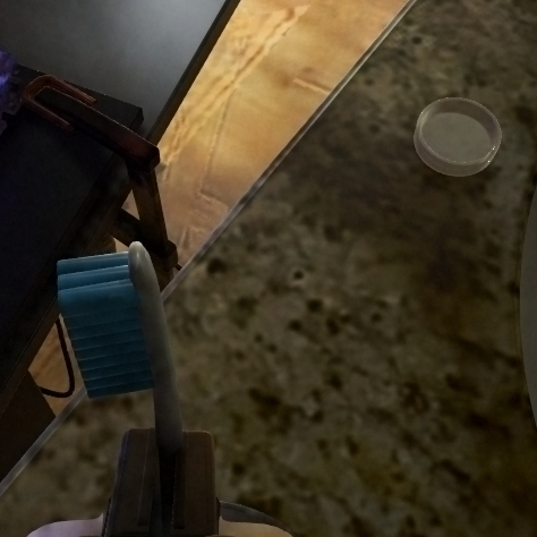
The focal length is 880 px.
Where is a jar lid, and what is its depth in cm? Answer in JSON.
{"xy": [463, 128], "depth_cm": 39.7}
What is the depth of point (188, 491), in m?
0.13
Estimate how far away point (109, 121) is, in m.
0.50
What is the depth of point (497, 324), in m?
0.35
